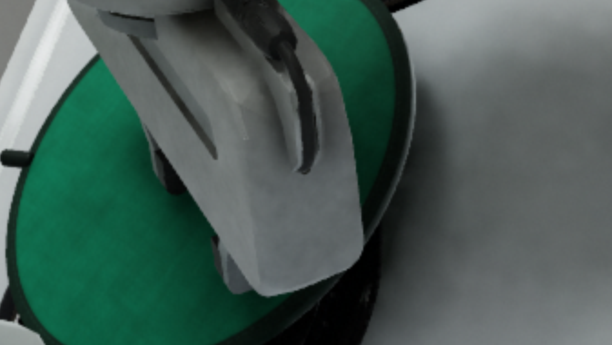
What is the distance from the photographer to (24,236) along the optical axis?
629 mm

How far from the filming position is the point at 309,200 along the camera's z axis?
44.5 cm

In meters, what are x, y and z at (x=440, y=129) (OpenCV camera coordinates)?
(0.051, -0.016, 0.580)

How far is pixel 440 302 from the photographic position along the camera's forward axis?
1.757ft

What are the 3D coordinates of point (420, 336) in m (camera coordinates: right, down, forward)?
(0.040, 0.058, 0.532)

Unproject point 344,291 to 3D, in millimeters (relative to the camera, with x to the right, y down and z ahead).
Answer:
(14, 44, 557)

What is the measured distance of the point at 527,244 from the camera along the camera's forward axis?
530mm

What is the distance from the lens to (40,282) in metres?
0.61

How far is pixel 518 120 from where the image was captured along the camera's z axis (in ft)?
1.84

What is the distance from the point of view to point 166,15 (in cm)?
46.4

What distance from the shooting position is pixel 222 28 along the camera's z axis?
1.487 feet

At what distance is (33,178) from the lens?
2.124ft

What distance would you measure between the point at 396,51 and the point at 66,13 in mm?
231
